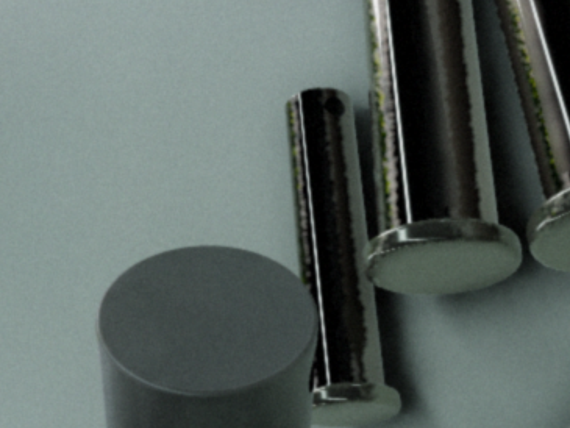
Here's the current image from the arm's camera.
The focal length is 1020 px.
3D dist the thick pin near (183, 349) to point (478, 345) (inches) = 4.0
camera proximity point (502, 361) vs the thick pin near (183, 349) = thick pin near (183, 349)
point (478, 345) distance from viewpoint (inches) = 6.9
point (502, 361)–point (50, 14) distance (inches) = 7.4
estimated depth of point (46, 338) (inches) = 10.4
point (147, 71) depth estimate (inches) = 10.3
